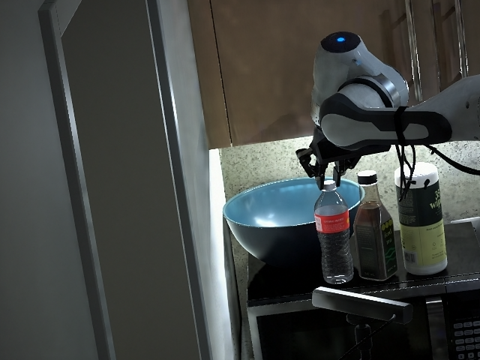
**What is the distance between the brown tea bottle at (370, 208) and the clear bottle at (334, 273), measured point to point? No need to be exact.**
15 centimeters

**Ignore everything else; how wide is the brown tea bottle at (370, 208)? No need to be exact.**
8 centimeters

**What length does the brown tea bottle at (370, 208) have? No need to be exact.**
19 centimeters

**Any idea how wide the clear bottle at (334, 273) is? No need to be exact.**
6 centimeters

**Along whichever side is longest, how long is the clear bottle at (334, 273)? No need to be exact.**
19 centimeters

